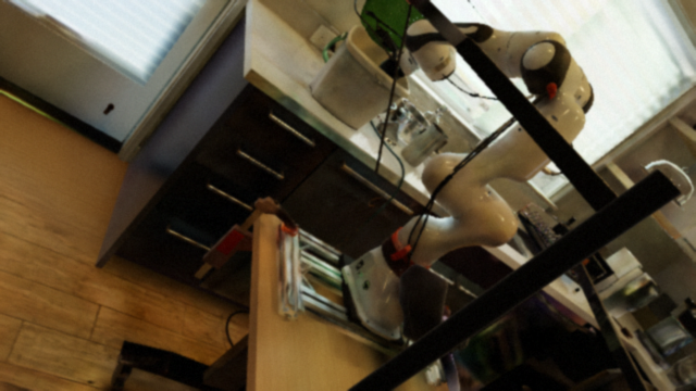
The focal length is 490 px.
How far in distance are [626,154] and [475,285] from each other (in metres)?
1.200

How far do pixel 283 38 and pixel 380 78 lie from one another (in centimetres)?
46.6

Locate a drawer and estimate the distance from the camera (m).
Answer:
(259,174), 1.552 m

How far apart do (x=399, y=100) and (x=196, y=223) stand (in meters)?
1.030

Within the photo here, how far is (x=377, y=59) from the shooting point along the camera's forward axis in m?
1.612

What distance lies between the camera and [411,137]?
6.350 feet

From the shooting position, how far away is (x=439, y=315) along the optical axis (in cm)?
104.2

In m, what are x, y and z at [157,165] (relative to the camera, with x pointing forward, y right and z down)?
(1.708, -0.661, -0.104)

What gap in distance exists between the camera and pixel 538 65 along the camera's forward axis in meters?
1.017

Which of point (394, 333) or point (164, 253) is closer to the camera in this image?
point (394, 333)

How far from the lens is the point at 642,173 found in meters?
2.667

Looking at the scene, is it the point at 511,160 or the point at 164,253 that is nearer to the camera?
the point at 511,160

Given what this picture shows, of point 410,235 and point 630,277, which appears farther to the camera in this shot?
point 630,277

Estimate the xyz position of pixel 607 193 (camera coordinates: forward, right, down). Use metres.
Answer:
(0.529, 0.278, -0.002)

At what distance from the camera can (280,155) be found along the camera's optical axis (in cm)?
152.1

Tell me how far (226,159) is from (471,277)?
1.119 metres

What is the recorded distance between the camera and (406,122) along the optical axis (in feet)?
6.239

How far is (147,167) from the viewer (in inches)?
71.35
